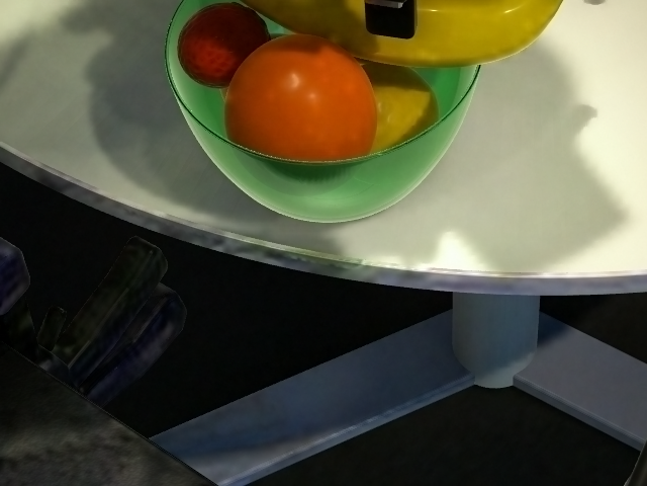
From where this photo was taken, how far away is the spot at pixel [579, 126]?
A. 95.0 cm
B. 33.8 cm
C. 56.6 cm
A
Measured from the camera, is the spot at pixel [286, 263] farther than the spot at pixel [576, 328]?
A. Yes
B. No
B
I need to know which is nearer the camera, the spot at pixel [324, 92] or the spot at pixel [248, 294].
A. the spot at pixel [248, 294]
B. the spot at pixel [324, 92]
B
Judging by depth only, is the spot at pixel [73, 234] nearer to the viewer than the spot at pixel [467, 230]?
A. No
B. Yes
A
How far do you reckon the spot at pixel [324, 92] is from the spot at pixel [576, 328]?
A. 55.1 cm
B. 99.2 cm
B
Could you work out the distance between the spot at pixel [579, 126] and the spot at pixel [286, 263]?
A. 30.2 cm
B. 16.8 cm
B
